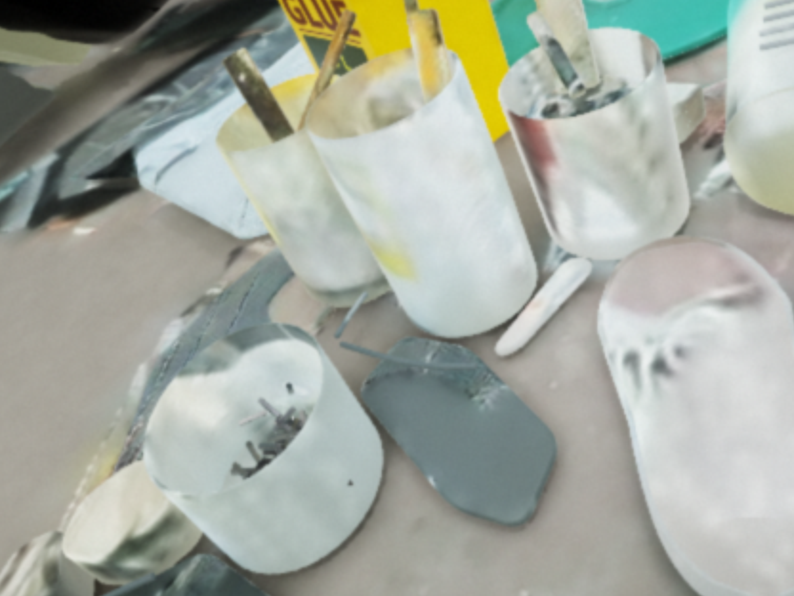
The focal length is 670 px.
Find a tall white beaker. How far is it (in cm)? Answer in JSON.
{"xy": [459, 209], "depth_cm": 28.9}
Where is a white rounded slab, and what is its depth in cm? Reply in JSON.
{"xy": [749, 505], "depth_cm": 18.5}
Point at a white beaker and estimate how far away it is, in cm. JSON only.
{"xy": [300, 449], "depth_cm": 24.8}
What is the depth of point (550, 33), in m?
0.303
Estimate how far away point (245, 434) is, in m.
0.332
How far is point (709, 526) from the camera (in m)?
0.189
